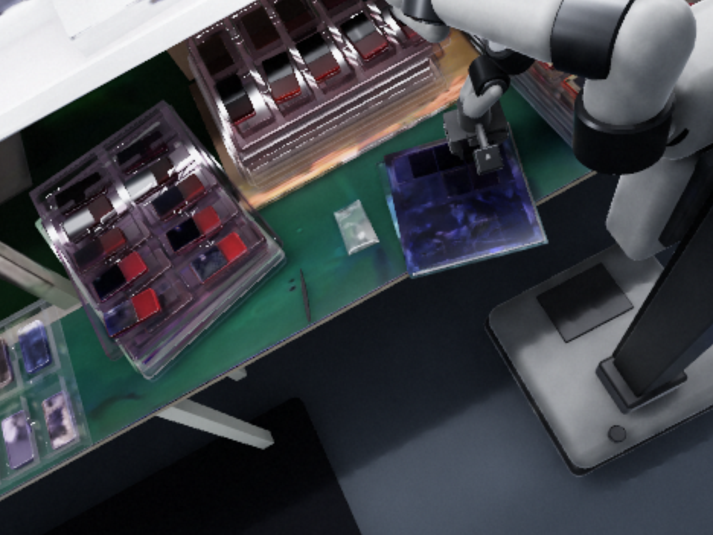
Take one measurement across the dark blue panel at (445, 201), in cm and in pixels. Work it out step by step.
True size: about 24.7 cm
Edges: (396, 214), (525, 180)
Size in pixels = sqrt((525 - 396)^2 + (214 - 180)^2) = 133 px
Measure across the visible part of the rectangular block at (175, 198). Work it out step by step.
True size: about 10.4 cm
Edges: (155, 213), (201, 182)
Size in pixels = sqrt((201 - 155)^2 + (213 - 182)^2) = 55 px
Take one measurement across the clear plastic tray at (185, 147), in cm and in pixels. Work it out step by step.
True size: about 33.7 cm
Edges: (70, 278), (217, 176)
Size in pixels = sqrt((217 - 70)^2 + (278 - 176)^2) = 179 px
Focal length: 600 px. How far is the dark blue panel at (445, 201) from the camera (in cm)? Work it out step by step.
Depth = focal length * true size / size in pixels = 600 * 24.7 / 133 = 111.4 cm
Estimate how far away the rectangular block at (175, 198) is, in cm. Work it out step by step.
Depth = focal length * true size / size in pixels = 600 * 10.4 / 55 = 113.5 cm
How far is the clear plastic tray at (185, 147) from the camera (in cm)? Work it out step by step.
Depth = focal length * true size / size in pixels = 600 * 33.7 / 179 = 113.0 cm
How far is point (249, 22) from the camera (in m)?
1.176
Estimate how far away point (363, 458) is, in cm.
173.8
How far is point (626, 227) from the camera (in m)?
0.898
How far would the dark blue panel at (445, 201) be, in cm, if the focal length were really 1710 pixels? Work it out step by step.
Depth = focal length * true size / size in pixels = 1710 * 24.7 / 133 = 317.6 cm
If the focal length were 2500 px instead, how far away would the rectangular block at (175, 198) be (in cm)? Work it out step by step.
Depth = focal length * true size / size in pixels = 2500 * 10.4 / 55 = 472.7 cm
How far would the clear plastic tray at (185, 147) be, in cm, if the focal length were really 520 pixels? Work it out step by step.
Depth = focal length * true size / size in pixels = 520 * 33.7 / 179 = 97.9 cm
